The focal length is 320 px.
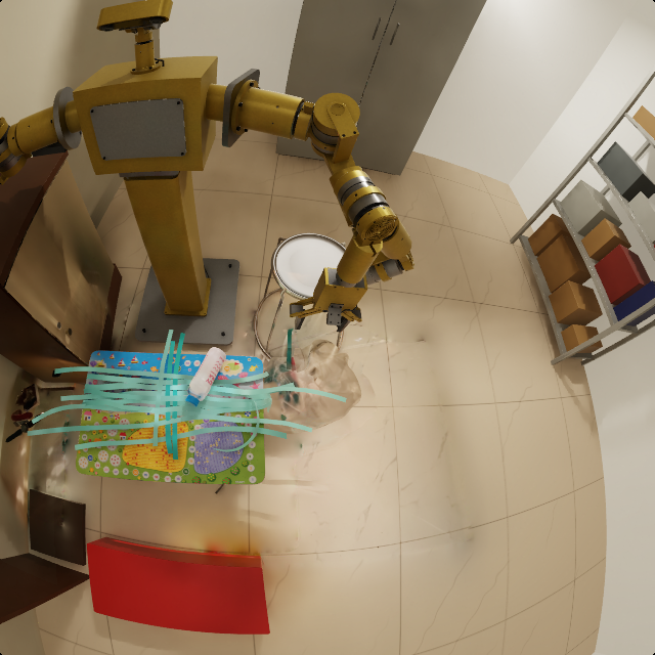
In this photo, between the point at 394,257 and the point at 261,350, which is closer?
the point at 394,257

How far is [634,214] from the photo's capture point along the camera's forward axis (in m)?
1.110

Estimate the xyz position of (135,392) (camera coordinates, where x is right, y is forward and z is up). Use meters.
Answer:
(-0.599, 0.855, -0.203)

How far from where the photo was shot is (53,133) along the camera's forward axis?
1.519 feet

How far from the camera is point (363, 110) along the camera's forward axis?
160.9 cm

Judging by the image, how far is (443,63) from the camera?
4.195ft

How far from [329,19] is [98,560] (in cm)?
252.8

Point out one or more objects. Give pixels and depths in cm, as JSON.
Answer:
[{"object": "light blue strip", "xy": [70, 428], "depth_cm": 72.4}, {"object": "white plastic bottle", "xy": [206, 370], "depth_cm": 88.4}, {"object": "metal stool", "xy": [302, 252], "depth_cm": 103.2}]

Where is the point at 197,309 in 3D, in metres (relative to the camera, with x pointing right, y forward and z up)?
(-0.557, 1.280, 0.076)

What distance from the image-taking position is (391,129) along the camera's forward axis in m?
1.730

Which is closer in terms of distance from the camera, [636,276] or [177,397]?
[177,397]

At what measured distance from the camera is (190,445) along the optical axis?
0.835 m

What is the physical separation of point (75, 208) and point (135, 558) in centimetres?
120.4

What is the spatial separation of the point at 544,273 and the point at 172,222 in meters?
2.271

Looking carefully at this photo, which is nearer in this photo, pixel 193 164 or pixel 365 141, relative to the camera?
pixel 193 164

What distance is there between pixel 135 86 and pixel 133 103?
42mm

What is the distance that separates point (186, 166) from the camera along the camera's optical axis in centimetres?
65.1

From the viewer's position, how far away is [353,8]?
1.022 m
